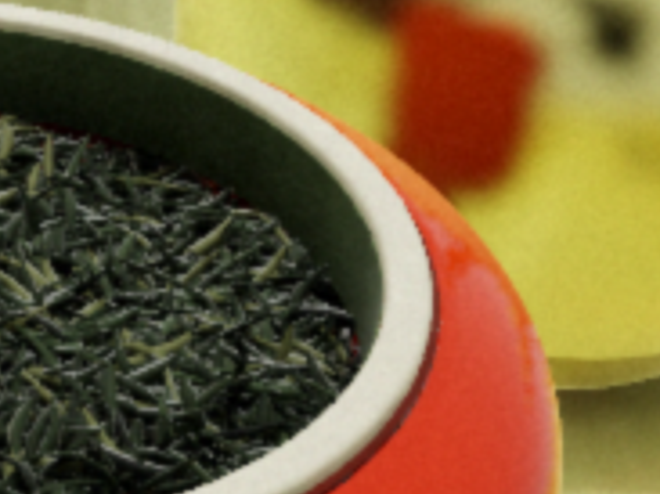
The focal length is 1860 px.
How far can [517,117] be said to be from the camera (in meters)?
0.29

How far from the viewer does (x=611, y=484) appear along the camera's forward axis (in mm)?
314

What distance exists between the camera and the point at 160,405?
0.17m

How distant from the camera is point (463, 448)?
15.8 centimetres

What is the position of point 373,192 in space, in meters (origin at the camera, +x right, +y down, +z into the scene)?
(0.004, -0.005, 0.184)

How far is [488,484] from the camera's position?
157 mm

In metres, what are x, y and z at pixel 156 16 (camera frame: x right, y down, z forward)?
(-0.041, -0.055, 0.441)

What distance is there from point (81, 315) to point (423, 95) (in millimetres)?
125

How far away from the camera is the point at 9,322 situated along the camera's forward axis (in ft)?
0.58

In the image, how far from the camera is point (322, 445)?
0.15 metres

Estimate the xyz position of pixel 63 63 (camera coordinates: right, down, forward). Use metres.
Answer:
(-0.030, -0.021, 0.207)

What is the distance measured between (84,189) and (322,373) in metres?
0.04

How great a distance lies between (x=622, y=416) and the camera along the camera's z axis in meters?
0.33

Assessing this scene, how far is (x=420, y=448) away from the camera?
0.15 m
